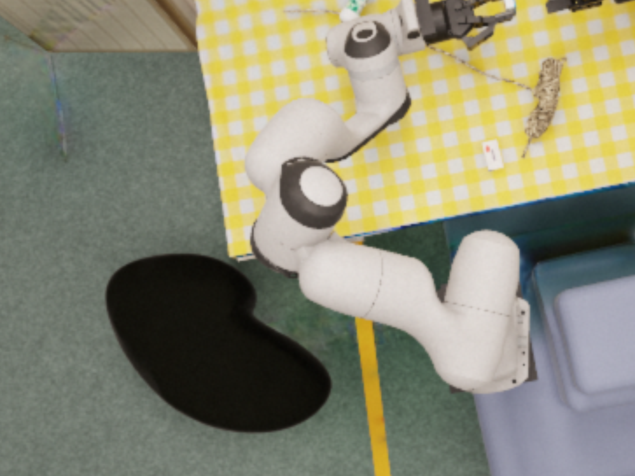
How far into the scene is the rope coil seen at <546, 84>, counting from the camera? (Unit: meters)
=> about 1.83 m
Distance from pixel <69, 167> to the rope coil seen at <546, 84>? (Unit: meters)
=> about 1.57 m
What depth would a depth sensor at the camera report for pixel <170, 434>? (Unit: meters)
=> about 2.71 m
i need the depth for pixel <81, 100>
(Unit: meters)
=> about 2.87 m
How far does pixel <450, 16> lie from the point of view of this shot? (Unit: meters)
=> about 1.73 m
Where along the depth axis is pixel <109, 67>, counting from the camera? (Unit: meters)
=> about 2.86 m
Range to pixel <558, 172>? (Unit: meters)
=> about 1.84 m
